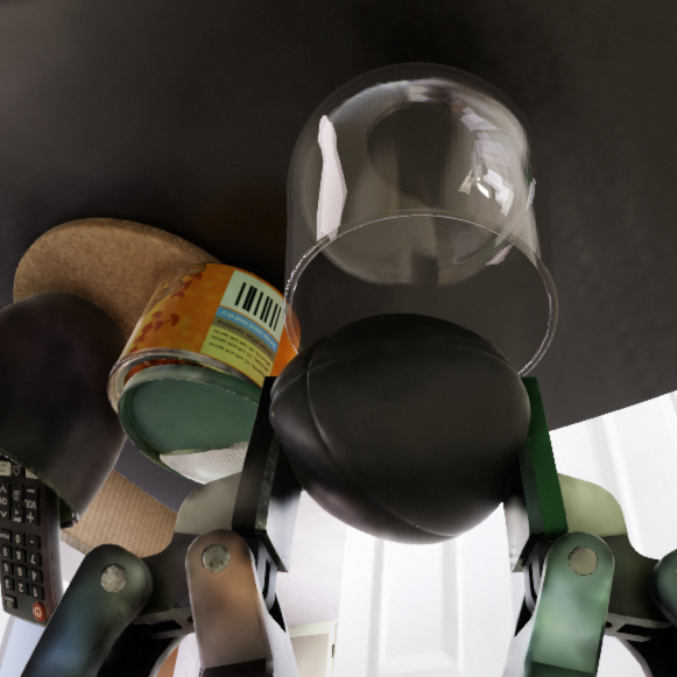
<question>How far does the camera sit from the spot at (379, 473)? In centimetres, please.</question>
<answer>About 9.1 centimetres.</answer>
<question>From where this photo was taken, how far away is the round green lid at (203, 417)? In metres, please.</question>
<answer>About 0.238 metres.</answer>
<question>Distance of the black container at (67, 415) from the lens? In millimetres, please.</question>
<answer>About 229 millimetres.</answer>
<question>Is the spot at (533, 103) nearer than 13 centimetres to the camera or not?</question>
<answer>No.</answer>
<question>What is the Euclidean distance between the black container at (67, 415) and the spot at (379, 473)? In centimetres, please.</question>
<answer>About 19.3 centimetres.</answer>
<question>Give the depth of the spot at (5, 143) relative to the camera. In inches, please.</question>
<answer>About 9.0 inches.</answer>
